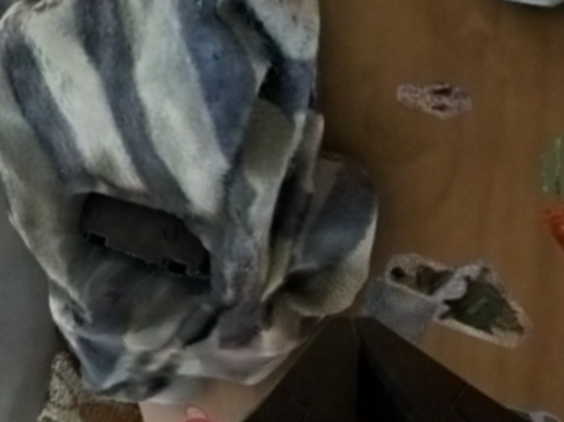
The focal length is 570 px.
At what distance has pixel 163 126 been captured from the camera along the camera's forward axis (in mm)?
200

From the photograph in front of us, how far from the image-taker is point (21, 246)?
3.945ft

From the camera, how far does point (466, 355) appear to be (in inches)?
9.94

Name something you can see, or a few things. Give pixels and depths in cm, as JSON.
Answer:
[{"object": "gray patterned cloth", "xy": [135, 15], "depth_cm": 19.5}]

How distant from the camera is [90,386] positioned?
0.298m

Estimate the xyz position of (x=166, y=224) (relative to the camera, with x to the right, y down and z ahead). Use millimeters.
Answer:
(-47, 6, 236)

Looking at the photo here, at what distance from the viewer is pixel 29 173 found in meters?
0.246

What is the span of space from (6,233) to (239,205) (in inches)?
43.49

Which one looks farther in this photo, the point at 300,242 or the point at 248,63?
the point at 300,242

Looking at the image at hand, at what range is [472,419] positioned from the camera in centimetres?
6.5

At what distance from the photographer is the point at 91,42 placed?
0.204 metres

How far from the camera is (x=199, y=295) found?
23.5cm

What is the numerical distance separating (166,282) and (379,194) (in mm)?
97

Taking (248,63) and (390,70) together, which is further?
(390,70)

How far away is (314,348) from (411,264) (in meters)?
0.165

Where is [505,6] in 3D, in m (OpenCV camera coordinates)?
(0.075, -0.068, 0.191)

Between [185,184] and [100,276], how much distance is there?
65mm
